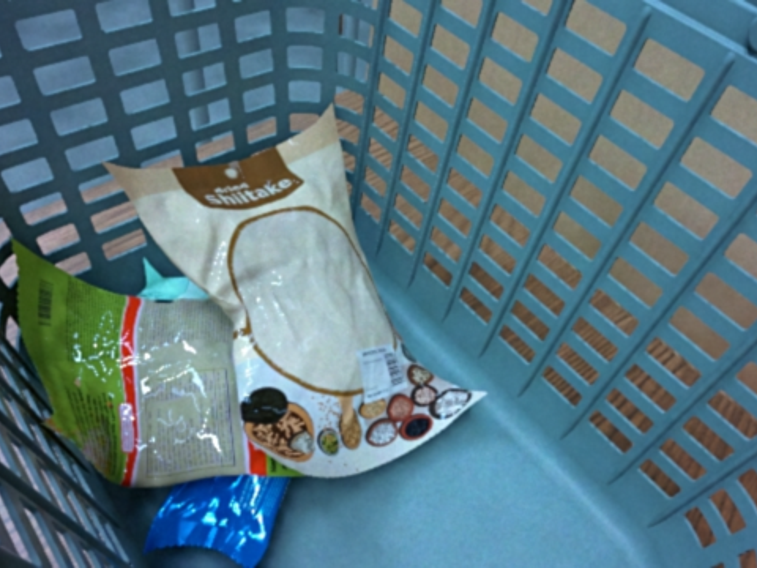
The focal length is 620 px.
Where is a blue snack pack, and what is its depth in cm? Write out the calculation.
Pixel: (242, 529)
Edge pixels: (160, 508), (274, 523)
Size in pixels = √((274 - 160)² + (523 - 508)²) = 115 px
True size ≈ 6.0 cm
Distance = focal length · true size / size in pixels = 620 · 6.0 / 115 = 32.3 cm
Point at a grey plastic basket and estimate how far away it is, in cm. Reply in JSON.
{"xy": [529, 486], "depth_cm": 37.4}
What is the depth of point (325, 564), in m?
0.331
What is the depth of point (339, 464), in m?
0.328
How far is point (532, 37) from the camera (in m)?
0.436
